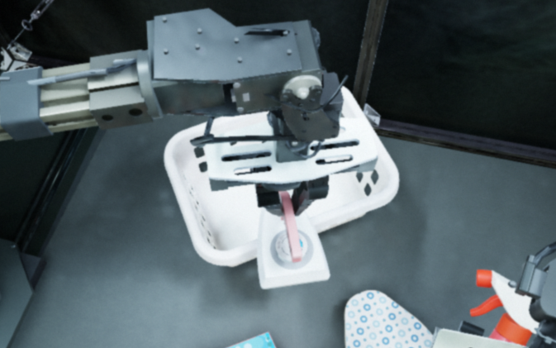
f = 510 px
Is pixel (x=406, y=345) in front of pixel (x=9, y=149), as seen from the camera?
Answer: yes
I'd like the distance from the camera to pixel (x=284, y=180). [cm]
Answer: Somewhere near 43.5 centimeters.
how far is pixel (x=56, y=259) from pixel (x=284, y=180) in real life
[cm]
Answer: Around 44.7 centimeters.
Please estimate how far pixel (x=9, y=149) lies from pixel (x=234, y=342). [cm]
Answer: My estimate is 48.8 centimeters.
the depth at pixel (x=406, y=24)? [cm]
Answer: The camera is 64.3 centimeters from pixel (x=406, y=24).
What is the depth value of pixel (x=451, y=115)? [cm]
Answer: 77.1 centimeters from the camera.
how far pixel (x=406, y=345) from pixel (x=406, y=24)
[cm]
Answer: 39.4 centimeters
